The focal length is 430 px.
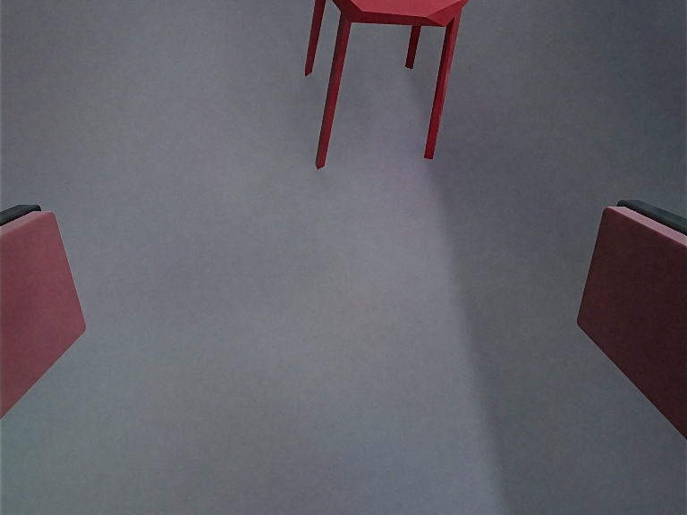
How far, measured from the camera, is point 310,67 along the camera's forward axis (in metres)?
1.130

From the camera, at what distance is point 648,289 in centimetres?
6.3

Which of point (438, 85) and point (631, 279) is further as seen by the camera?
point (438, 85)

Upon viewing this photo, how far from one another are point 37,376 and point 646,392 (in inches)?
3.63

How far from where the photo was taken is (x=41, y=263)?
2.70 inches

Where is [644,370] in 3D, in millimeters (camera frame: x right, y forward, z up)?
(44, 64, -17)

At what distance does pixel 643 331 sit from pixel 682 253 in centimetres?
1.4

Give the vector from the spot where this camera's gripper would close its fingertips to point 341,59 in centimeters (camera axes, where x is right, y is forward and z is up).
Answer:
(-0.2, 70.1, 35.8)

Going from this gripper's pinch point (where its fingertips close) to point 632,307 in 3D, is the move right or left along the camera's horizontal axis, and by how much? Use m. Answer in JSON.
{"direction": "right", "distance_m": 0.046}

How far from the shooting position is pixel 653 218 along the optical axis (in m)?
0.066

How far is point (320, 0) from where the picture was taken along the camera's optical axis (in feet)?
2.950

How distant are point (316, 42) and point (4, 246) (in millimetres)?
1103

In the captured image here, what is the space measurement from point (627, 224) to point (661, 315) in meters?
0.015

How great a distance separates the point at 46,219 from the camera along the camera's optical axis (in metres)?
0.070

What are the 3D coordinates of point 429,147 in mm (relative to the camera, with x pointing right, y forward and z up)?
(211, 1060, 268)

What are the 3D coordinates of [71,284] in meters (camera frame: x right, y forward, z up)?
(-0.048, 0.076, -0.005)

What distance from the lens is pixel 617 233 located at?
0.070 m

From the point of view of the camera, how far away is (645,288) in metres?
0.064

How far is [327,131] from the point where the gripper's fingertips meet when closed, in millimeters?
920

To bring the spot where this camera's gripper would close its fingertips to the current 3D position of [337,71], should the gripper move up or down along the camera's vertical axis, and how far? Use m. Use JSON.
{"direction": "up", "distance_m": 0.346}

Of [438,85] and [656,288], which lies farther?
[438,85]

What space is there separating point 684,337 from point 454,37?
33.00 inches

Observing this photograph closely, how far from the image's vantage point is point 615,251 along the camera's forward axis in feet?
0.230

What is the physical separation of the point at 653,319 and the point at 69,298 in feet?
0.306
